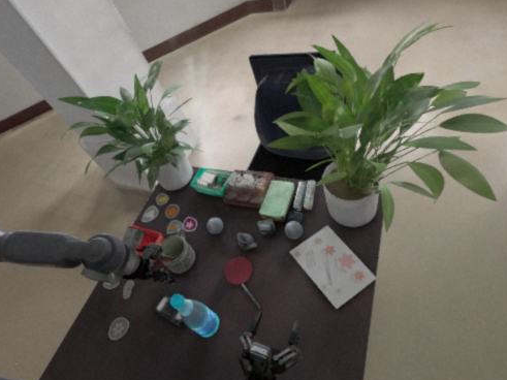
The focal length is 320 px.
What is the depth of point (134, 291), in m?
1.076
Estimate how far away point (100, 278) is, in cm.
71.8
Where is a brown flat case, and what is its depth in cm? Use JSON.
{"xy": [236, 196], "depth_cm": 115.8}
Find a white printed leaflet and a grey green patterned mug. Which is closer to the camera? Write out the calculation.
White printed leaflet: pixel (335, 263), depth ~ 93.7 cm
Grey green patterned mug: pixel (173, 248), depth ~ 111.2 cm
Depths: 93.7 < 111.2
Closer to the camera: white printed leaflet
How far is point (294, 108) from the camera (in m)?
1.358
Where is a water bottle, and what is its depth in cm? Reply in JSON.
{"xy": [195, 319], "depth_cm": 81.7}
